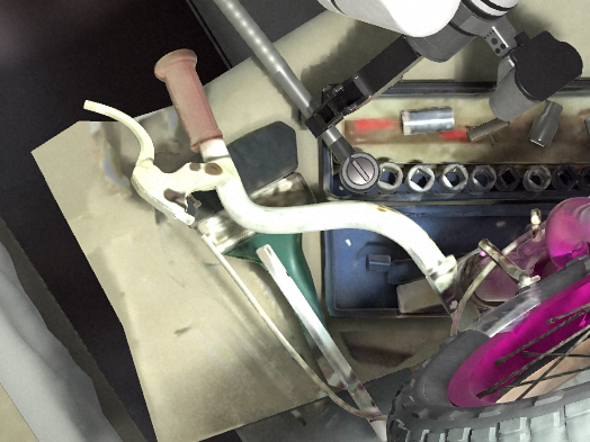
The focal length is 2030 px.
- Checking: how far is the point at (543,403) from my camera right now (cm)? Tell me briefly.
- The point at (543,403) sits about 107cm away.
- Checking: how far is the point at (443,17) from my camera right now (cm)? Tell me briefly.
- The point at (443,17) sits about 140cm away.
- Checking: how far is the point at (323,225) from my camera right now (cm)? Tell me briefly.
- The point at (323,225) sits about 166cm away.
